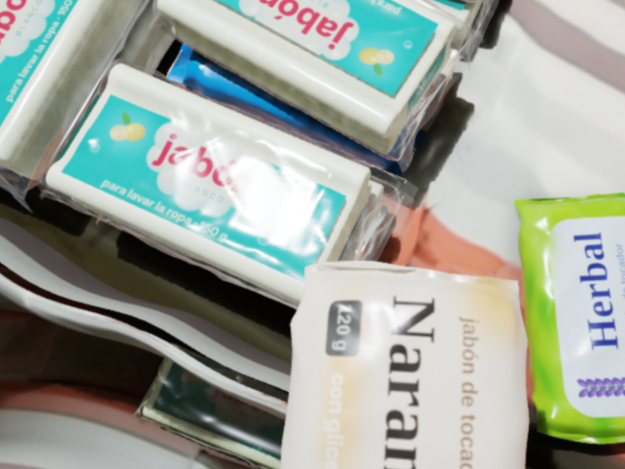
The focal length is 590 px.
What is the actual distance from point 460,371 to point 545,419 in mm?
116

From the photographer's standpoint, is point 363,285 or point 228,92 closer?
point 363,285

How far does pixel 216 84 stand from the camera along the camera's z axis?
0.269 m

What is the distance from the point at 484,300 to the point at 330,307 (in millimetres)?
36

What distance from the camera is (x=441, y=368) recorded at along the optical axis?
0.427 ft

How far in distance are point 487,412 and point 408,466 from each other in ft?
0.068

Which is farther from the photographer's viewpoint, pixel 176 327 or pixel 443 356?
pixel 176 327

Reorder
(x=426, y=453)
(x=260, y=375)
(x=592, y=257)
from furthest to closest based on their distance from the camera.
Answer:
(x=592, y=257)
(x=260, y=375)
(x=426, y=453)

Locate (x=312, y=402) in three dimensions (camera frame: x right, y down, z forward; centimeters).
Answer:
(0.0, 3.8, 13.4)

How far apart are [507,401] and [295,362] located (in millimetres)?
49

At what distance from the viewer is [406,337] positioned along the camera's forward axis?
13.2 centimetres

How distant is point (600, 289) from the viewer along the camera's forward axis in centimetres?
22.7

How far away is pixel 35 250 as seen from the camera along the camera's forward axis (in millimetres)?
266

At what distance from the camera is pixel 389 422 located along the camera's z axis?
0.422 feet

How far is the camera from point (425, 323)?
133 millimetres

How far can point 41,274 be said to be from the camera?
0.235 m

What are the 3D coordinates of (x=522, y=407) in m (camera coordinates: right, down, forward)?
(0.048, 0.039, 0.130)
